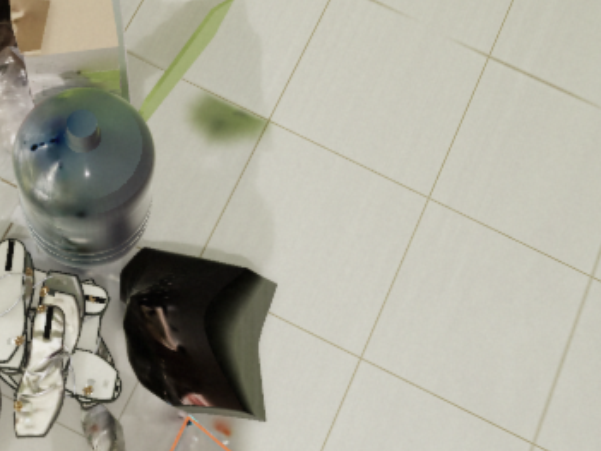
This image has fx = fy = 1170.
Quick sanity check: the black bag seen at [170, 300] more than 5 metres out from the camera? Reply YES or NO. NO
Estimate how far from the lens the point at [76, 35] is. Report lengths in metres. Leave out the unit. 2.14
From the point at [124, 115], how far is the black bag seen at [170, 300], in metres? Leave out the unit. 0.39
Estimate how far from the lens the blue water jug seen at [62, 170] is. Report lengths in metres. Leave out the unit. 2.10
